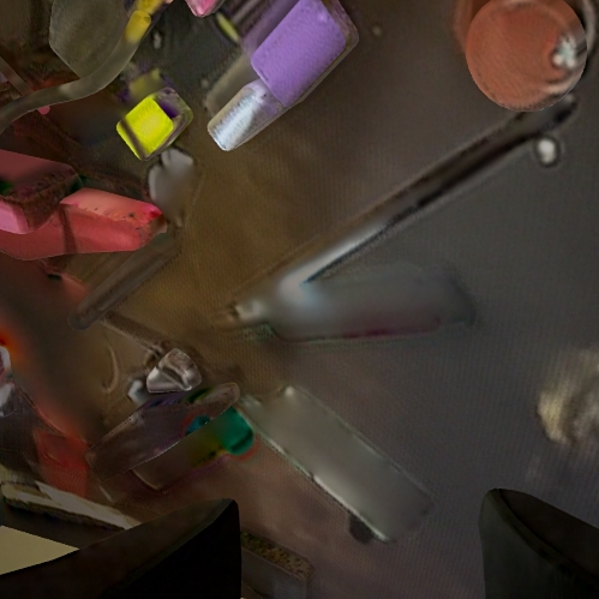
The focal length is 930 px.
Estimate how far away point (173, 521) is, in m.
0.086
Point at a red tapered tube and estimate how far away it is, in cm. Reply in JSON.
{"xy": [78, 226], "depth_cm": 35.6}
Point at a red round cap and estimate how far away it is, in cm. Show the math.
Position in the image: (521, 55)
Endpoints: (476, 82), (577, 15)
Size in pixels = sqrt((577 - 476)^2 + (82 - 15)^2) = 121 px
True size ≈ 3.1 cm
Depth = focal length * true size / size in pixels = 930 * 3.1 / 121 = 23.8 cm
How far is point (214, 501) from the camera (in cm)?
10.0
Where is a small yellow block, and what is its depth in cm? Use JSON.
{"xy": [160, 132], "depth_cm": 31.5}
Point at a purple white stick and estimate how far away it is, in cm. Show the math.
Position in the image: (288, 47)
Endpoints: (257, 50), (306, 97)
Size in pixels = sqrt((306 - 257)^2 + (97 - 50)^2) = 68 px
True size ≈ 2.0 cm
Depth = focal length * true size / size in pixels = 930 * 2.0 / 68 = 27.4 cm
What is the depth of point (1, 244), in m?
0.389
